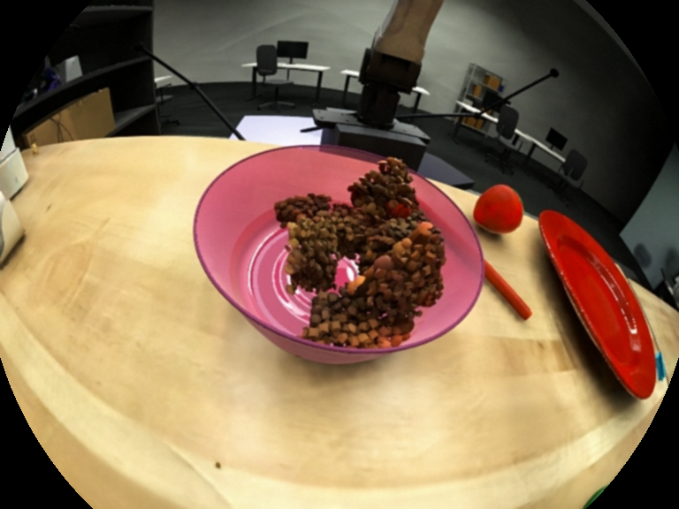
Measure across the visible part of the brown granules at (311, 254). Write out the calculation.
Real size ≈ 3.2 cm
Endpoints: (310, 219), (313, 288)
Size in the image = √((313 − 310)² + (288 − 219)²) = 69 px
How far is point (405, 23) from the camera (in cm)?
18.2
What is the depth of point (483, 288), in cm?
14.5
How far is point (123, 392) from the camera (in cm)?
6.3
